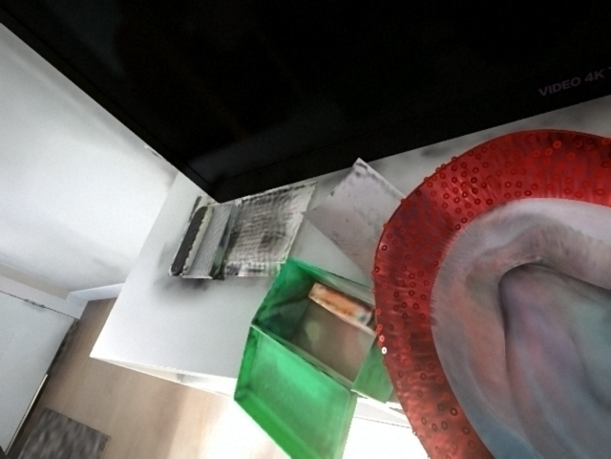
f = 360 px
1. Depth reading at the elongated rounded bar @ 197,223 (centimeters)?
62.9 cm.
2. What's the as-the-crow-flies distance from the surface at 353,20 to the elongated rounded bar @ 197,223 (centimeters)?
43.1 cm.
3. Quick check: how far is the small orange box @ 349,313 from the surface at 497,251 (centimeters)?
12.4 cm.
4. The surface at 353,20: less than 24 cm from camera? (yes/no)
No.
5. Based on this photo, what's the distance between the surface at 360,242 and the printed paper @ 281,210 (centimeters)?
17.2 cm.
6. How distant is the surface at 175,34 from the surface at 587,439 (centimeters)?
45.7 cm.
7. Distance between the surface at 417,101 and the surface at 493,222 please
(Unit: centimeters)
15.3 cm.
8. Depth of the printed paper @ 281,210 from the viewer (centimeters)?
54.8 cm.
